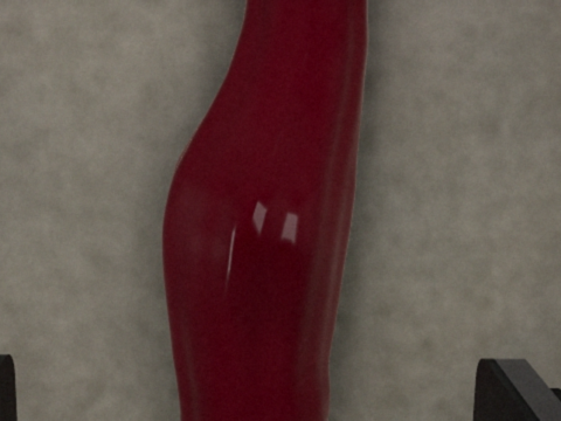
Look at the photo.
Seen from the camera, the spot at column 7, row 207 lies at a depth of 23 cm.
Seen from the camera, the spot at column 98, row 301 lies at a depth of 23 cm.
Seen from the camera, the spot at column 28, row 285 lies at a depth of 23 cm.
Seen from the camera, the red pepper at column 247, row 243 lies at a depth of 18 cm.
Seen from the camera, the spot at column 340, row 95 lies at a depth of 19 cm.
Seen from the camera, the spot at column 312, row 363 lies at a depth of 21 cm.
